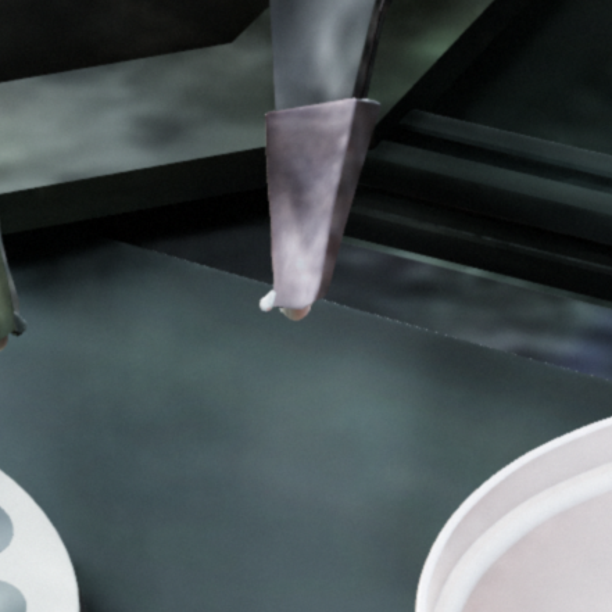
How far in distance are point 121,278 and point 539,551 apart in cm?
16.5

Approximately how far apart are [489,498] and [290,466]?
10.9cm

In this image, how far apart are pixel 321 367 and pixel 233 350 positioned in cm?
1.7

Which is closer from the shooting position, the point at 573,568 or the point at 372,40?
the point at 372,40

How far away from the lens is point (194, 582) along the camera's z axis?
28.86 inches

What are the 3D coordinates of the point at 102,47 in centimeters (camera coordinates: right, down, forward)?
(-4.0, -5.0, 82.9)

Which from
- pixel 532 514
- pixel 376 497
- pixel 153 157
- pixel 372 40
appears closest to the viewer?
pixel 372 40

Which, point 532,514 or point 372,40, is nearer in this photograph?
point 372,40

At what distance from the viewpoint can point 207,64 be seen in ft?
2.727

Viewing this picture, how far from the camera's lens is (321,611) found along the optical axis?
0.726 meters

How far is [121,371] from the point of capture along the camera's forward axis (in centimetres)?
78.5

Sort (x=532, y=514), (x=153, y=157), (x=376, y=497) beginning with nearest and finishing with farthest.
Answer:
(x=532, y=514)
(x=376, y=497)
(x=153, y=157)

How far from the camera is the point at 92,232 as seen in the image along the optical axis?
0.826 metres

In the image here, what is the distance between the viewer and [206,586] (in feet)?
2.402

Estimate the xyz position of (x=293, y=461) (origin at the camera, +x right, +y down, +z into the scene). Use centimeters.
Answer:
(-0.2, 2.8, 76.2)

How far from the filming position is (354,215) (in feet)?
2.693

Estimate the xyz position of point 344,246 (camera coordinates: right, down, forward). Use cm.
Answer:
(0.7, -1.1, 82.2)

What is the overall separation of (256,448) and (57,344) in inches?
1.95

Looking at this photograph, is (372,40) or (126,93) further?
(126,93)

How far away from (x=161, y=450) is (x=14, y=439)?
2.7cm

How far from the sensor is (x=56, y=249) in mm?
818

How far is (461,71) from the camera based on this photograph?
2.772ft
